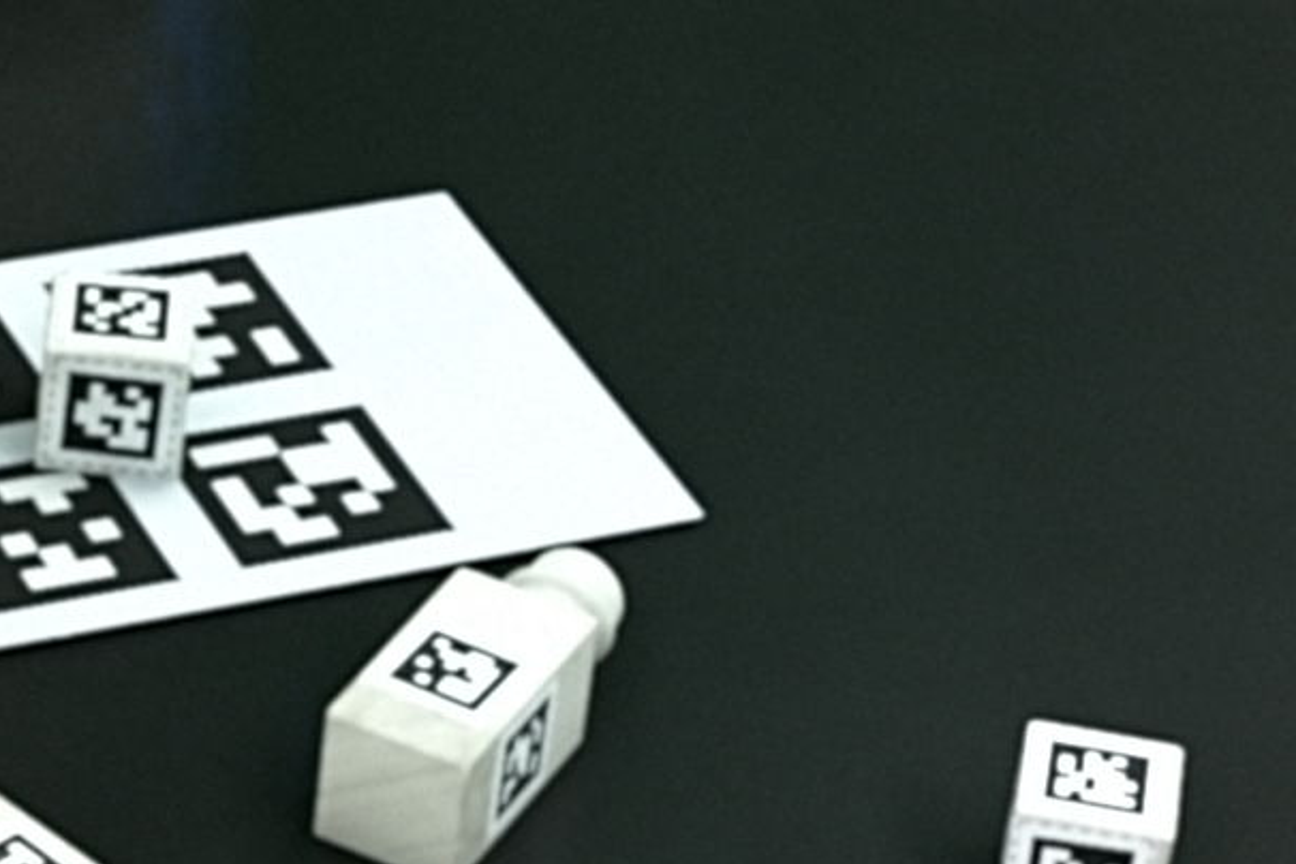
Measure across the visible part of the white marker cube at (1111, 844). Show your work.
Physical span ~ 3.0 cm
Endpoints: (1009, 826), (1169, 855)
Span in pixels = sqrt((1169 - 1009)**2 + (855 - 826)**2) = 163 px
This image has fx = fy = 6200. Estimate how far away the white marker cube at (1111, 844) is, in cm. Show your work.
Distance from the camera = focal length * physical span / span in pixels = 6200 * 3.0 / 163 = 114.1 cm
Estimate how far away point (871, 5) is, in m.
1.456
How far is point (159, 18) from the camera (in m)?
1.417
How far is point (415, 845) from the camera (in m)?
1.166
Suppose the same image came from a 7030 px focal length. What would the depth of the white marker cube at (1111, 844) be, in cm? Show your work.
Distance from the camera = focal length * physical span / span in pixels = 7030 * 3.0 / 163 = 129.4 cm
